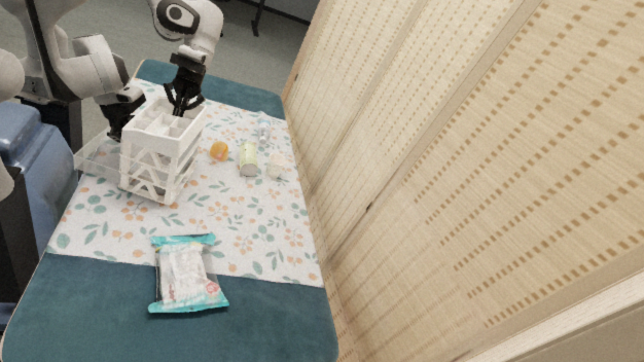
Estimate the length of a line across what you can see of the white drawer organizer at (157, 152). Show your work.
Actual span ≈ 28.8 cm
Edges: (124, 190), (156, 98)
Span in pixels = √((156 - 124)² + (190 - 98)²) = 97 px
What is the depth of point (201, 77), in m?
0.941
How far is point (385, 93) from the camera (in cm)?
125.7
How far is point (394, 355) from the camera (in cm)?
103.3
